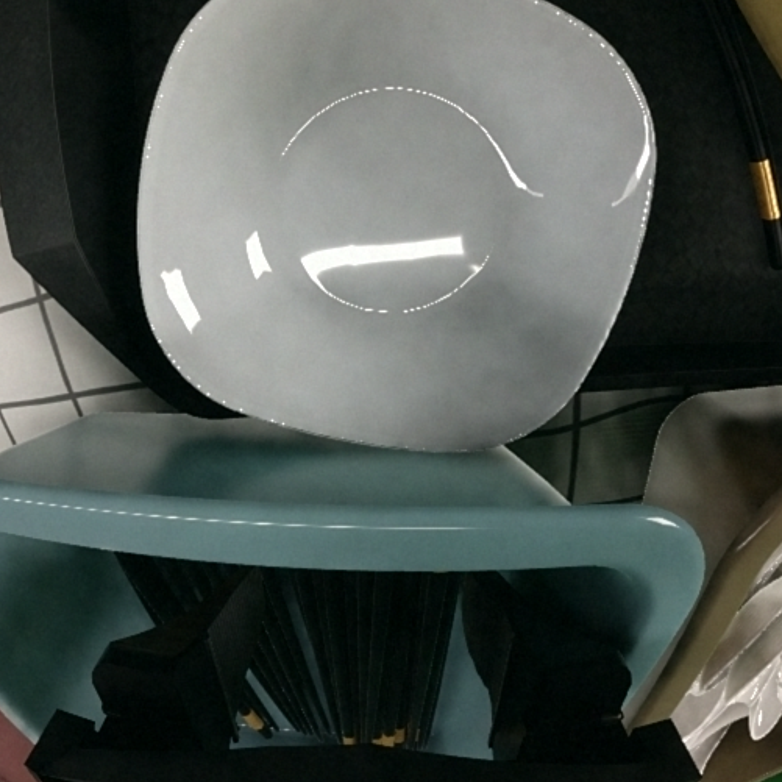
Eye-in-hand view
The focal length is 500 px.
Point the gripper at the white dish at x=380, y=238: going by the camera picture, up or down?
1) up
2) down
1) up
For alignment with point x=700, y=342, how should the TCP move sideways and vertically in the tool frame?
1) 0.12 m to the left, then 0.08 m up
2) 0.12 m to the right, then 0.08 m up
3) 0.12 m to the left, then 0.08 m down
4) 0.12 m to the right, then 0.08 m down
2) 0.12 m to the right, then 0.08 m up
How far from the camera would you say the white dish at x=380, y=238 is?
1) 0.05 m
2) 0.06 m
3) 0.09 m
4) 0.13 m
4) 0.13 m
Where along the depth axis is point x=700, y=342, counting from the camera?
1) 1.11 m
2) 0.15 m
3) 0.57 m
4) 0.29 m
2) 0.15 m
